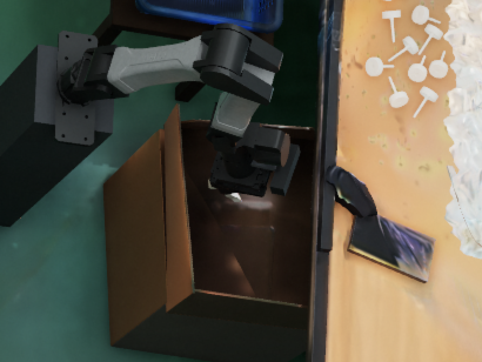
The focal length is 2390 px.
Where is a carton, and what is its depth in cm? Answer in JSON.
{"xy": [127, 252], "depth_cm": 455.6}
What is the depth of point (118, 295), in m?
4.605
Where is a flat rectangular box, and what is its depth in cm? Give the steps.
Pixel: (410, 256)
Endpoints: (351, 228), (431, 261)
Apparent size = sqrt((431 - 351)**2 + (261 - 228)**2) = 87 px
True size ~ 16.0 cm
Distance = focal length * true size / apparent size = 2390 * 16.0 / 87 = 439.5 cm
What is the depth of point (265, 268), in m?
4.407
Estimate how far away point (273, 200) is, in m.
4.444
